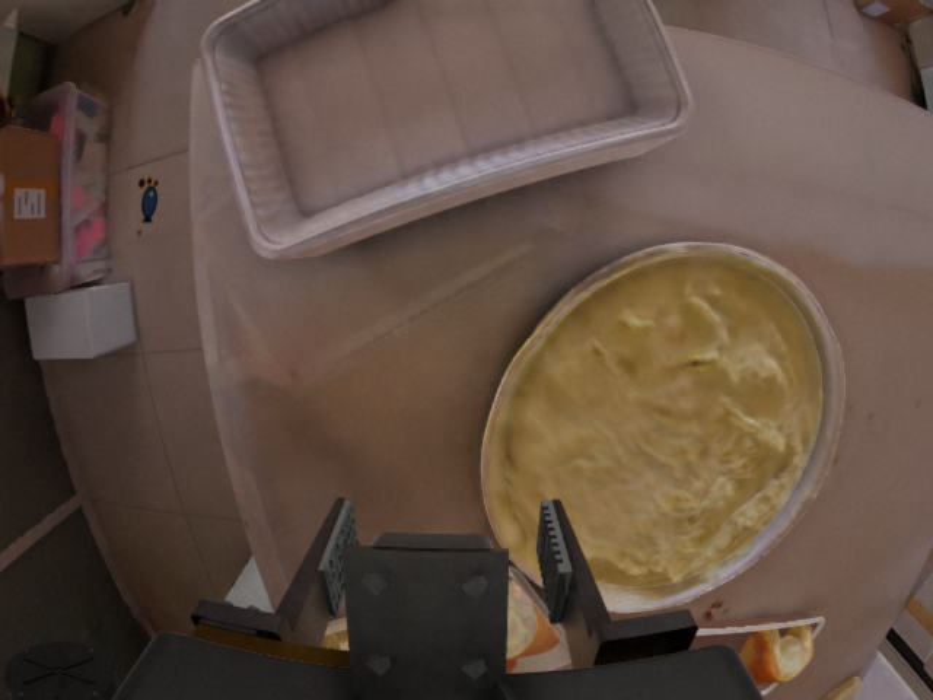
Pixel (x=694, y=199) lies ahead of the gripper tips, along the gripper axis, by 13.4 cm.
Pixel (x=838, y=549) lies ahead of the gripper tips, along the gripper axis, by 11.9 cm.
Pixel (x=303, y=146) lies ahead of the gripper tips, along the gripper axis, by 8.3 cm.
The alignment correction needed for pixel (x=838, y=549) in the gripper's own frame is 38.9 cm to the right and 17.8 cm down.
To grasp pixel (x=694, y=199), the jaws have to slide right.
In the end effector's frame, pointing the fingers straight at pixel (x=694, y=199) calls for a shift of 15.2 cm to the right and 13.0 cm up.
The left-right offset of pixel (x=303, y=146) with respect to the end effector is 7.3 cm to the left.
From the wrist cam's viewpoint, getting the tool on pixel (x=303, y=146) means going up.
